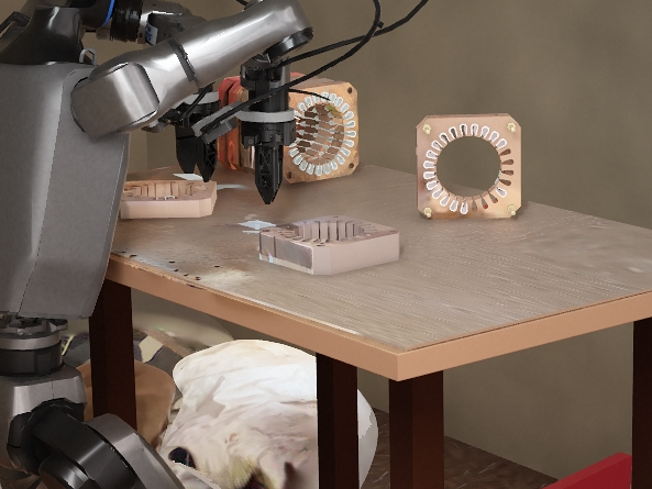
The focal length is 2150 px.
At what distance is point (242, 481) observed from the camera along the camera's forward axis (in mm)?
3954

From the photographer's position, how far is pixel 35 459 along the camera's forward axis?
8.040ft

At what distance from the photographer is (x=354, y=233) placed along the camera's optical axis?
2.53 meters

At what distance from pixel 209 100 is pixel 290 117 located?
0.563 feet

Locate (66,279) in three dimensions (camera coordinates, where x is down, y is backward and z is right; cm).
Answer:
(3.9, -240.7, -29.1)

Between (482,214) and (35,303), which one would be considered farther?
(482,214)

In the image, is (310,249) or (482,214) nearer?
(310,249)

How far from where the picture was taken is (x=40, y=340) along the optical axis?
2.46 metres

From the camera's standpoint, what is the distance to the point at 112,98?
2335 millimetres

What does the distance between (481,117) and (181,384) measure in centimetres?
166.3

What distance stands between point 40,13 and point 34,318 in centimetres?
34.8

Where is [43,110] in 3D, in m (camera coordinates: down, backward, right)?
(-0.147, -2.357, -0.310)

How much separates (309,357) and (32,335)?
1809mm

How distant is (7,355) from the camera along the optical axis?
2451mm

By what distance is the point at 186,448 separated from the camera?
156.58 inches

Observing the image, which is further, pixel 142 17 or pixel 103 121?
pixel 142 17

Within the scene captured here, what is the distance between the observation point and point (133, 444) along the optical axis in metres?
2.42
